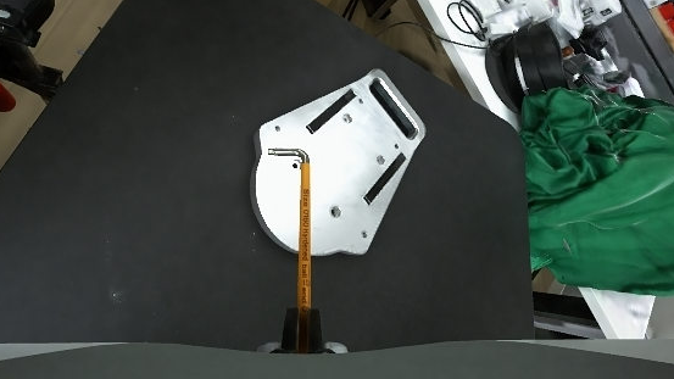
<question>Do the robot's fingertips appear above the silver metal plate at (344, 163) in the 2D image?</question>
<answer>No.</answer>
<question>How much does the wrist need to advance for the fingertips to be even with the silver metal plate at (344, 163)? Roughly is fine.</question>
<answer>8 inches along the approach axis.</answer>
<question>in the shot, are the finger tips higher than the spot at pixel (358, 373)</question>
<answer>Yes.</answer>
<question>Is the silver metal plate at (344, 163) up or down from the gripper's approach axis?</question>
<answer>Move up.</answer>
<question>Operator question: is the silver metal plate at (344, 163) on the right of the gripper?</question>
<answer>Yes</answer>
